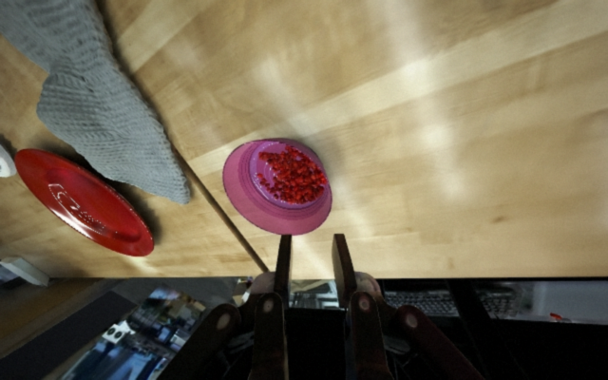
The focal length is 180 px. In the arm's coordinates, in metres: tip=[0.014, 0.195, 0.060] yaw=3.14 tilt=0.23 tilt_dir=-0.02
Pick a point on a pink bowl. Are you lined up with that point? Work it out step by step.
Pink bowl: at (293, 219)
Spot straight below the gripper: (327, 179)
Offset right in the image ≈ -0.039 m
Offset up in the image ≈ -0.061 m
Image right, in the arm's axes = (cos(yaw), sin(yaw)) = (cos(3.14), sin(3.14)) = (-1.000, 0.002)
Image up, in the arm's axes = (-sin(yaw), cos(yaw)) = (-0.002, -1.000)
Move = offset right × image right + offset up × image up = -0.039 × (-1.000, 0.002) + (-0.061) × (-0.002, -1.000) = (0.039, 0.061) m
New position = tip + move = (0.014, 0.195) + (0.039, 0.061) = (0.053, 0.256) m
Distance to move = √(0.039² + 0.061²) = 0.072 m
Lined up (within 0.02 m)? 0.072 ≥ 0.02, so no
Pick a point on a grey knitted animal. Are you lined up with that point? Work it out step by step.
Grey knitted animal: at (112, 112)
Spot straight below the gripper: (327, 179)
Offset right in the image ≈ -0.262 m
Offset up in the image ≈ 0.060 m
Image right, in the arm's axes = (cos(yaw), sin(yaw)) = (cos(3.14), sin(3.14)) = (-1.000, 0.002)
Image up, in the arm's axes = (-sin(yaw), cos(yaw)) = (-0.002, -1.000)
Move = offset right × image right + offset up × image up = -0.262 × (-1.000, 0.002) + 0.060 × (-0.002, -1.000) = (0.262, -0.061) m
New position = tip + move = (0.014, 0.195) + (0.262, -0.061) = (0.276, 0.134) m
Distance to move = √(0.262² + (-0.061)²) = 0.269 m
Lined up (within 0.02 m)? 0.269 ≥ 0.02, so no
